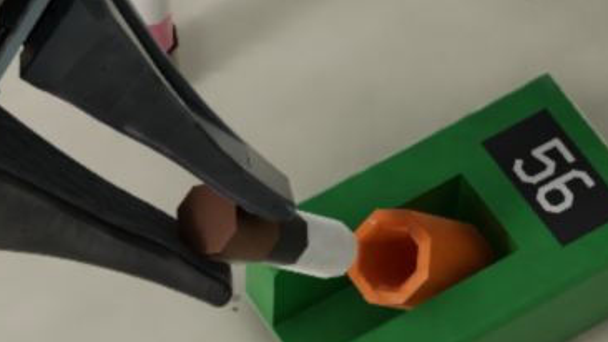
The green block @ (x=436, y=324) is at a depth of 29.0 in.
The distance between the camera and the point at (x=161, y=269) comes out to 26.5 in.
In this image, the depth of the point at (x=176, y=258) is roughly 26.5 in.
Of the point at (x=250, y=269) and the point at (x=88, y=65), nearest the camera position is the point at (x=88, y=65).
